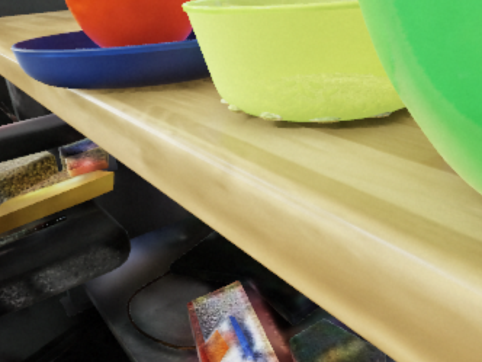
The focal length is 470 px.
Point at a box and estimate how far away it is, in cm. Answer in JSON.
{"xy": [235, 354], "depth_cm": 81.3}
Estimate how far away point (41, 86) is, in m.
0.373
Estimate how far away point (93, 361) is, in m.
1.099
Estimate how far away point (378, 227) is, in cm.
11.4
